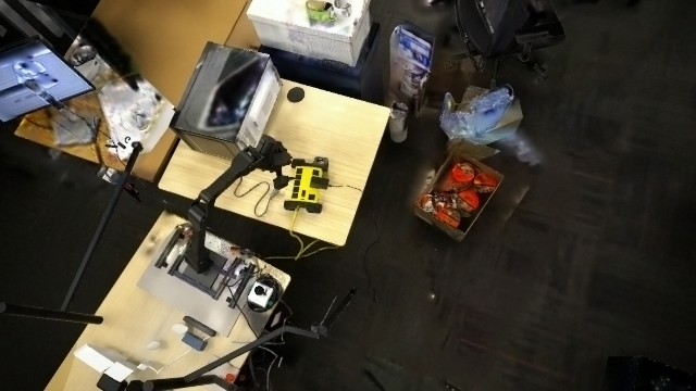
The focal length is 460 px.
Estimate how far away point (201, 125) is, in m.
1.865
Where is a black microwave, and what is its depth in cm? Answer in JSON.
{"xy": [235, 78], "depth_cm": 192.4}
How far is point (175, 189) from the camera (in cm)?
207.0
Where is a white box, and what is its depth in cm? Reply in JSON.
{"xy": [298, 40], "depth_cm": 222.7}
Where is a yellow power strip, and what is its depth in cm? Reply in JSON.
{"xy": [312, 197], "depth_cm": 195.0}
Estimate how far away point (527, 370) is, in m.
2.451
